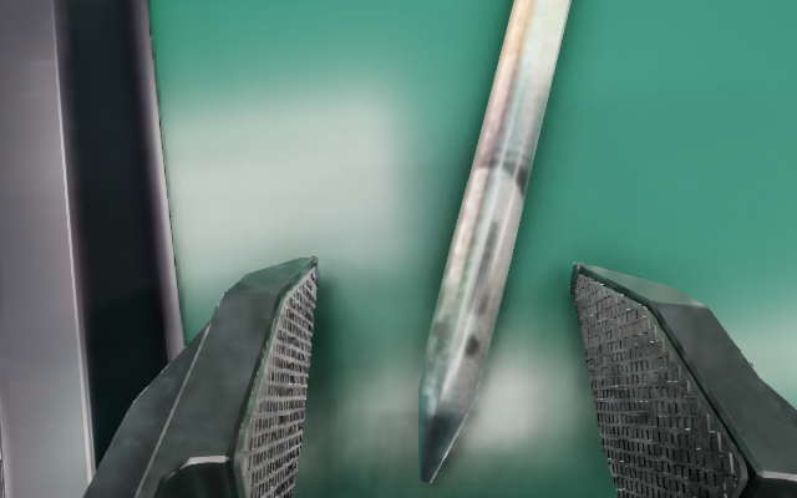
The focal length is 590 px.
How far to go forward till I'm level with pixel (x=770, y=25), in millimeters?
~41 millimeters

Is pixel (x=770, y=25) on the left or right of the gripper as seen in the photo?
right

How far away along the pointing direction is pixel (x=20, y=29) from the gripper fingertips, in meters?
~0.011 meters

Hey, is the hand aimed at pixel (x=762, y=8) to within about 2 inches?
no

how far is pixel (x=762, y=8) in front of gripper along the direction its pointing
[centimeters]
~4.4 centimeters

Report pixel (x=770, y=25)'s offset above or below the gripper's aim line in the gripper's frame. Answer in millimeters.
up: 34 millimeters

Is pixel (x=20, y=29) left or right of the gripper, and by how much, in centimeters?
left: 6.7 centimeters

